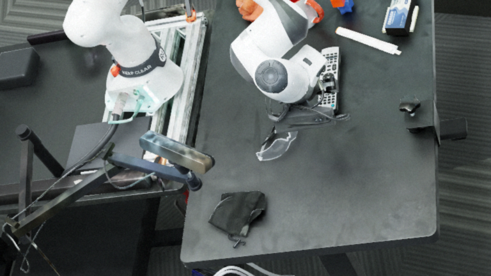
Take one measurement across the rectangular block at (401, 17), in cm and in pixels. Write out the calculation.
Physical size ≈ 6.0 cm
Edge pixels: (388, 14), (411, 20)
Size in pixels = sqrt((411 - 388)^2 + (20 - 14)^2) = 24 px
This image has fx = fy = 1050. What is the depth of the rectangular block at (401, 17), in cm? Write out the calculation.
Depth = focal length * physical size / size in pixels = 1050 * 6.0 / 24 = 262.5 cm
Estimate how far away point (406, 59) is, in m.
2.551
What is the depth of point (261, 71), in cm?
215.1
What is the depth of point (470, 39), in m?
3.595
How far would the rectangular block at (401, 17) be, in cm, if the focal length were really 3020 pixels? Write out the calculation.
Depth = focal length * physical size / size in pixels = 3020 * 6.0 / 24 = 755.0 cm
